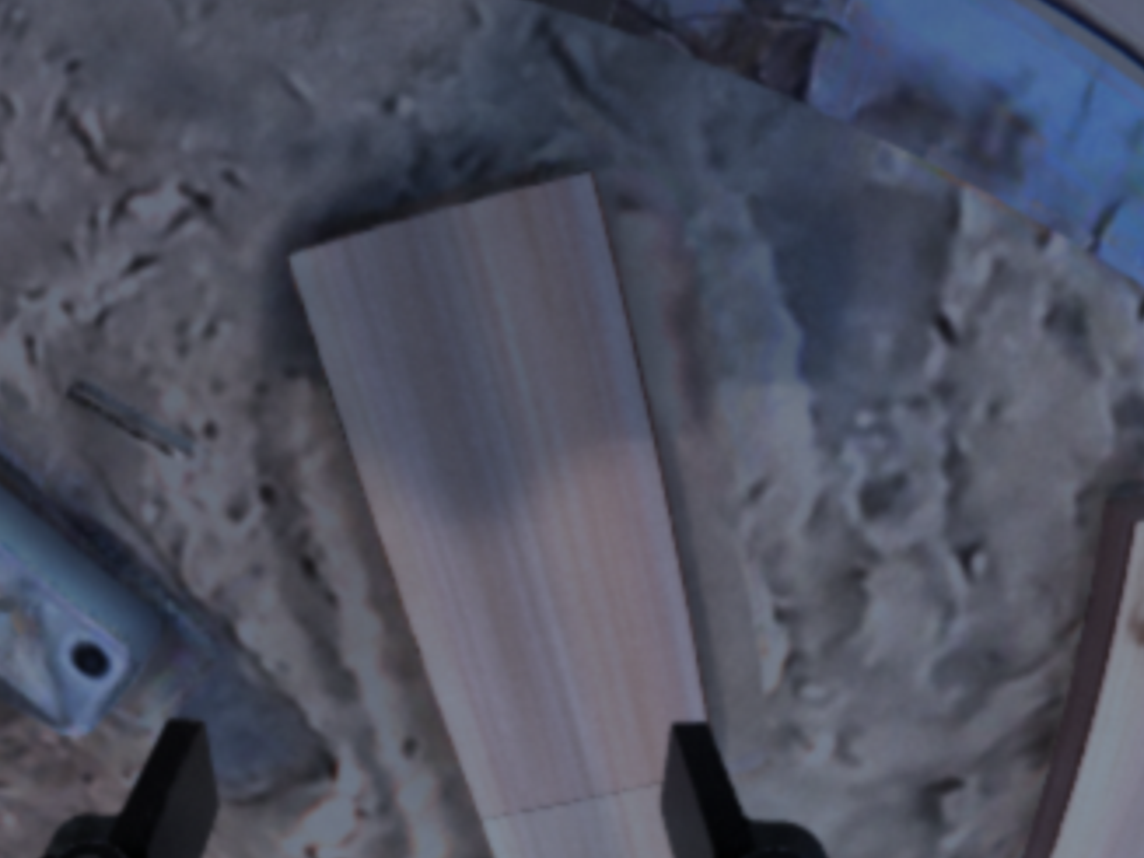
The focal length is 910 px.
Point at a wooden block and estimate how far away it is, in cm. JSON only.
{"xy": [477, 316], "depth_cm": 21.3}
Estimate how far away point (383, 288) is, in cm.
21.1
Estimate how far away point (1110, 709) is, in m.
0.269
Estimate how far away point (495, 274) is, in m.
0.209
